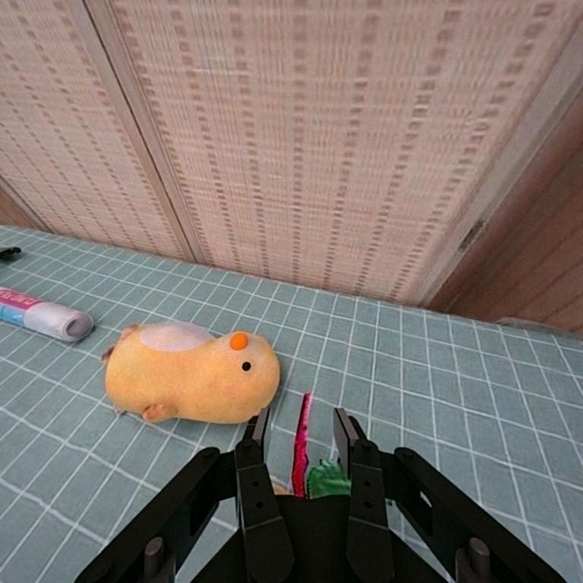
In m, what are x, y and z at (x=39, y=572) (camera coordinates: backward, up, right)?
(-0.195, -0.254, -0.227)

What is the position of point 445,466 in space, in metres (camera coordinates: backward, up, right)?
(-0.244, -0.198, 0.174)

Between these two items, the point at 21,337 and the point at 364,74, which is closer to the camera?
the point at 364,74

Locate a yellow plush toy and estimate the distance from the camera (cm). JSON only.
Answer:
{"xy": [239, 382], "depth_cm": 22.5}

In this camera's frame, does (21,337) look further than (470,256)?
Yes

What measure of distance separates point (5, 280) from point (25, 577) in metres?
0.505

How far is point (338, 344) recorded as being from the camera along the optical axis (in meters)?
0.344

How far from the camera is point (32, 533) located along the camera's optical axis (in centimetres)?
21.1

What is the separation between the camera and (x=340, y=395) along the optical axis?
293 millimetres

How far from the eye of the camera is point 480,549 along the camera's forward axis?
0.066m

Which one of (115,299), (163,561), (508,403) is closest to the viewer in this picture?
(163,561)

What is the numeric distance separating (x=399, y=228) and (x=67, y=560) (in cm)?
51.2

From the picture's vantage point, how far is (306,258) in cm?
40.5

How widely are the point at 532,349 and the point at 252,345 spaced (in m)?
0.433

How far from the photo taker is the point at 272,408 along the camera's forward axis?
28.3 centimetres

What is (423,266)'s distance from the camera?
0.346 m

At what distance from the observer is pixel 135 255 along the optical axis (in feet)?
1.608

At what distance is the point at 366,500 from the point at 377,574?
23 millimetres
